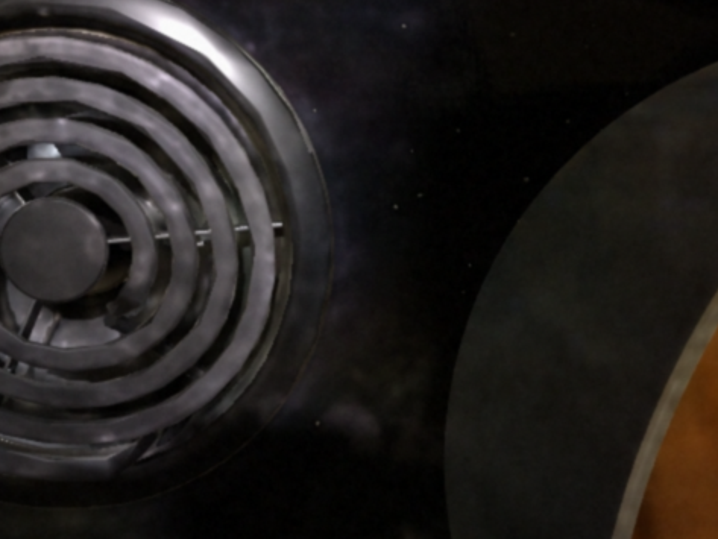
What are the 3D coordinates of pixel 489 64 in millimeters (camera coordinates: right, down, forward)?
(45, -71, 315)

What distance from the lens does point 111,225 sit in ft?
1.140

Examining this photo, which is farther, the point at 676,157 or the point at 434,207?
the point at 434,207

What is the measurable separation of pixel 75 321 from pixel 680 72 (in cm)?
24.3

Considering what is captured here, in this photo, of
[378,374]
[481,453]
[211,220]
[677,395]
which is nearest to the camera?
[677,395]

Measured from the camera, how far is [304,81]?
31.2 cm

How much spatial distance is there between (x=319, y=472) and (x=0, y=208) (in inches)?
6.12

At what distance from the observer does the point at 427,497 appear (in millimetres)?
335

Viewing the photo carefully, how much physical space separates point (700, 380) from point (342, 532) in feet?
0.483

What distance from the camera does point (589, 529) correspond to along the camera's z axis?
127mm

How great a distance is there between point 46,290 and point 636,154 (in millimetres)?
207

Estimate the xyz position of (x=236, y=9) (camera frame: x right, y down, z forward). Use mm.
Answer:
(-42, -88, 308)

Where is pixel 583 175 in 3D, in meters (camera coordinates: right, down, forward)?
(0.051, -0.022, 0.206)

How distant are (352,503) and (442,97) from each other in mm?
150

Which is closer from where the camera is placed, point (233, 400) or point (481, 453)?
point (481, 453)

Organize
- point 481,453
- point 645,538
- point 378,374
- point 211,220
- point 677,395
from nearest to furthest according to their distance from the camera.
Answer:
point 677,395 → point 481,453 → point 645,538 → point 211,220 → point 378,374

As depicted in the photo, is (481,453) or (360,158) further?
(360,158)

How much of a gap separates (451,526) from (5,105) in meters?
0.195

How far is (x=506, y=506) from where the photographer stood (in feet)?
0.554

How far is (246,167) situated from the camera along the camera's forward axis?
12.00 inches

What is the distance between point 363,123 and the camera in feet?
1.034

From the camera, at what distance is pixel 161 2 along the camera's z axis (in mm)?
303

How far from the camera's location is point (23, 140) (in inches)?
11.78
